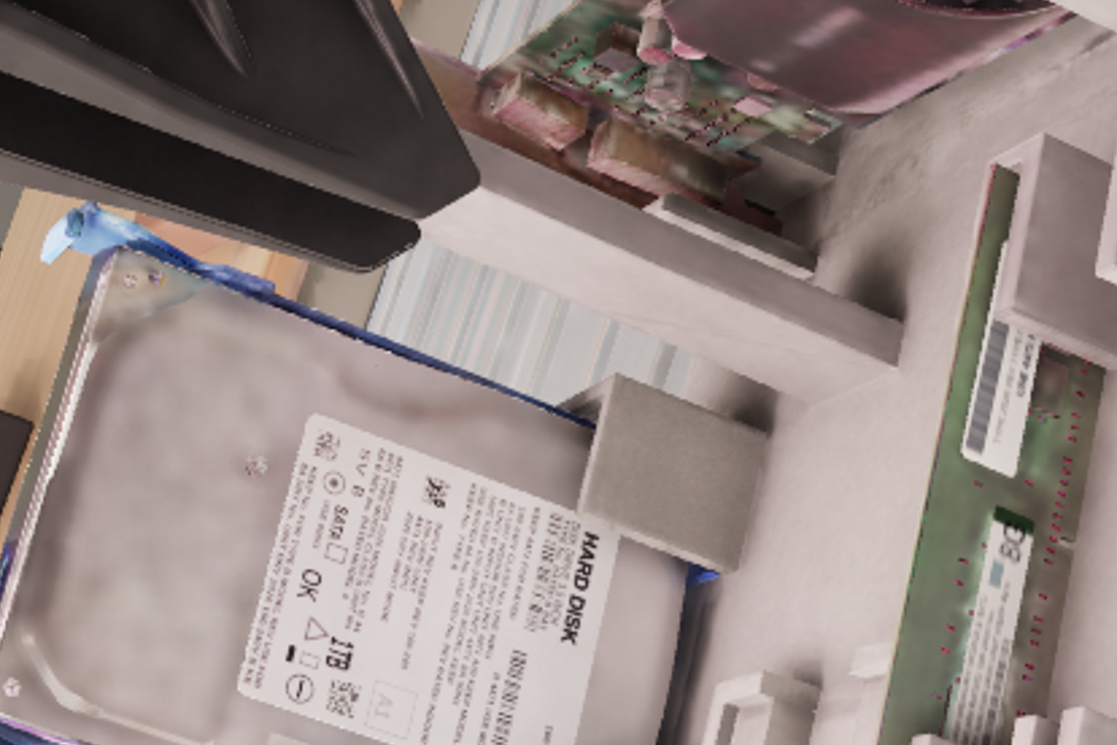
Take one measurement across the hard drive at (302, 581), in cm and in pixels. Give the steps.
Physical size ≈ 14.4 cm
Endpoints: (22, 485), (663, 706)
Apparent size = √((663 - 22)² + (706 - 485)²) = 678 px
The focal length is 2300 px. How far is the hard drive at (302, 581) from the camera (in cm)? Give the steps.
Depth = focal length · physical size / apparent size = 2300 · 14.4 / 678 = 48.8 cm
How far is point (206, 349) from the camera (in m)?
0.472
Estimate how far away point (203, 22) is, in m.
0.314
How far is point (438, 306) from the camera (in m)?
0.774
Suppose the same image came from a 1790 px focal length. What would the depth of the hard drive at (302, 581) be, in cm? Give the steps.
Depth = focal length · physical size / apparent size = 1790 · 14.4 / 678 = 38.0 cm
